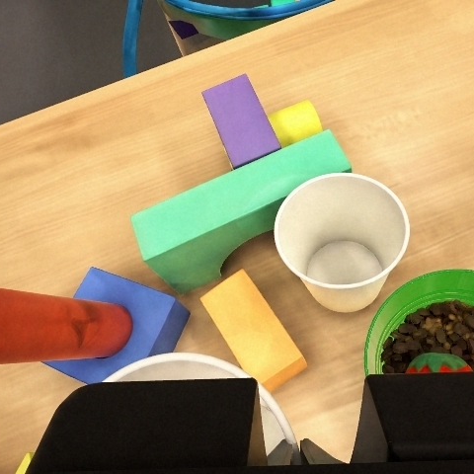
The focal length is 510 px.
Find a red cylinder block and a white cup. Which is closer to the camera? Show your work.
Red cylinder block: pixel (38, 333), depth ~ 25.7 cm
White cup: pixel (335, 250), depth ~ 39.0 cm
Depths: 25.7 < 39.0
Answer: red cylinder block
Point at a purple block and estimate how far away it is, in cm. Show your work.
Position in the image: (244, 115)
Edge pixels: (217, 131), (264, 110)
Span in pixels = sqrt((264 - 217)**2 + (131 - 110)**2) = 51 px
Actual span ~ 3.7 cm
Depth = focal length * actual span / span in pixels = 510 * 3.7 / 51 = 37.0 cm
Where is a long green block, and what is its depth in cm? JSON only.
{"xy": [185, 259], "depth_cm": 35.5}
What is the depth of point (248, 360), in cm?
33.5
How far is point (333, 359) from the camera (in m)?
0.365
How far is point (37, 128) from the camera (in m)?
0.498
